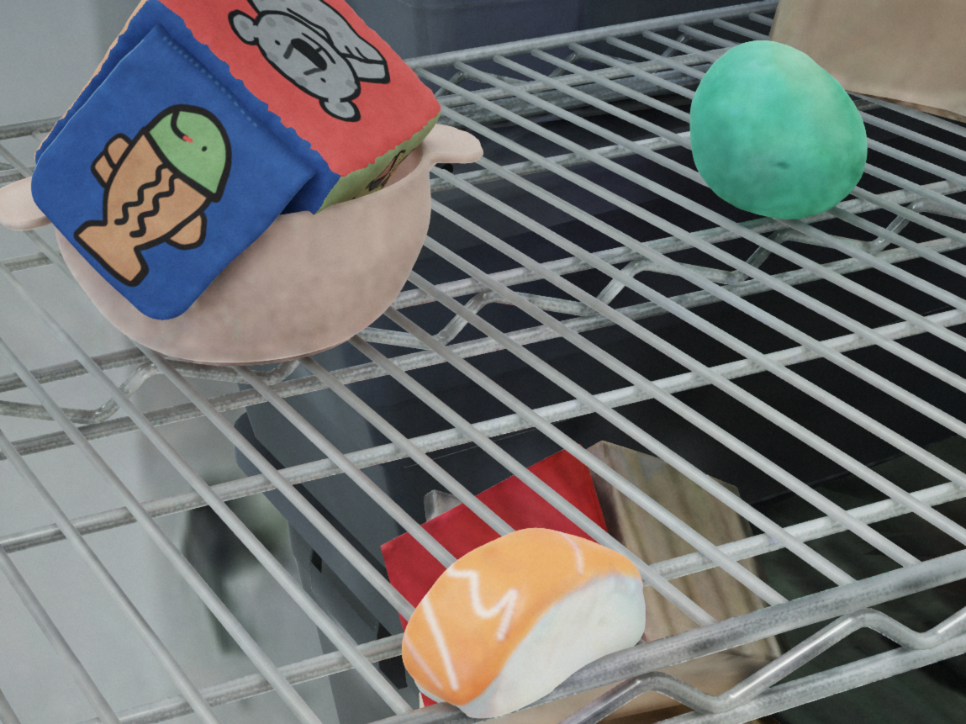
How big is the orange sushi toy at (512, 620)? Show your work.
Real size: about 5.7 cm
Edge pixels: (412, 677), (625, 557)
Size in the image = sqrt((625 - 412)^2 + (677 - 557)^2) = 244 px
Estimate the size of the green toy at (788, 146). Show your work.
Real size: about 6.6 cm
Edge pixels: (704, 75), (846, 196)
Size in the image = sqrt((846 - 704)^2 + (196 - 75)^2) = 187 px
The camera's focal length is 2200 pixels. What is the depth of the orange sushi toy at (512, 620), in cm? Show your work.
Distance = focal length * real size / size in the image = 2200 * 5.7 / 244 = 51.4 cm
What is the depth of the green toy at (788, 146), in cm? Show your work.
Distance = focal length * real size / size in the image = 2200 * 6.6 / 187 = 77.6 cm
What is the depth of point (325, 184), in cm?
63.9
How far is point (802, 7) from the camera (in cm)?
96.5
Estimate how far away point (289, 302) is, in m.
0.657
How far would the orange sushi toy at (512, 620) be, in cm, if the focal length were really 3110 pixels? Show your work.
Distance = focal length * real size / size in the image = 3110 * 5.7 / 244 = 72.7 cm
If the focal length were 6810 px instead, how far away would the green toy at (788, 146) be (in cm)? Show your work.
Distance = focal length * real size / size in the image = 6810 * 6.6 / 187 = 240.4 cm
